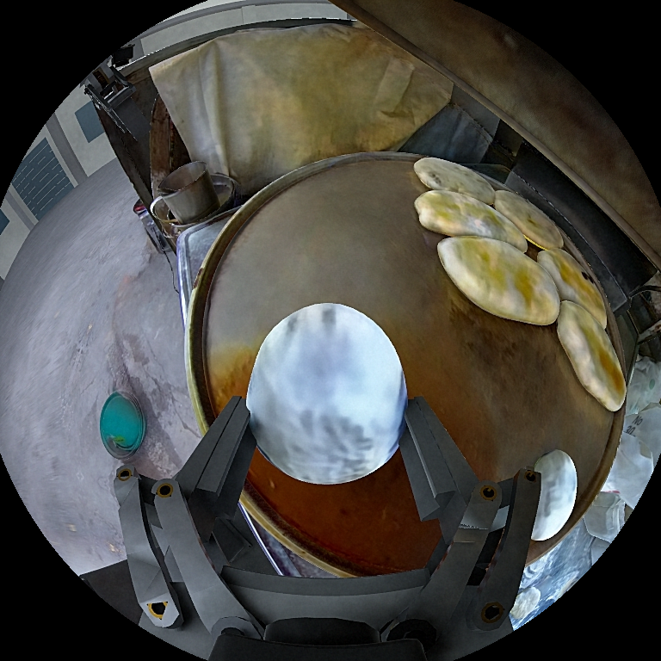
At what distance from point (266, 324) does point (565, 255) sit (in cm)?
41.3

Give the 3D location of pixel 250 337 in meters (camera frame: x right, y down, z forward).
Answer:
(-0.070, 0.006, 0.202)

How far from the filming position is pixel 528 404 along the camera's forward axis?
0.552ft

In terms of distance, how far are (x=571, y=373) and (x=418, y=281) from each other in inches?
8.55

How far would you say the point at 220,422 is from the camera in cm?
9.3

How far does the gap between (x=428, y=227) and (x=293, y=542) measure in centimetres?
33.1

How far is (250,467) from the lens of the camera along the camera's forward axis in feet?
0.511

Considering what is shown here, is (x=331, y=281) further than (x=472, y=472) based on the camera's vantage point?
Yes

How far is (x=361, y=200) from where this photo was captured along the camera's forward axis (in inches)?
11.26

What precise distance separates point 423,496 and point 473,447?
120mm

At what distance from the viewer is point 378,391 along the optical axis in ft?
0.309

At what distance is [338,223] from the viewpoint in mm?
264

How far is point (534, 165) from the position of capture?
27.9 centimetres

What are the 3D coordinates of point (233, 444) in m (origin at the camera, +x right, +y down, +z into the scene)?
(-0.038, 0.044, 0.082)

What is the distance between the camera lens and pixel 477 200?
265mm

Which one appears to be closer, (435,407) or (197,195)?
(435,407)

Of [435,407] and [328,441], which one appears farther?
[435,407]
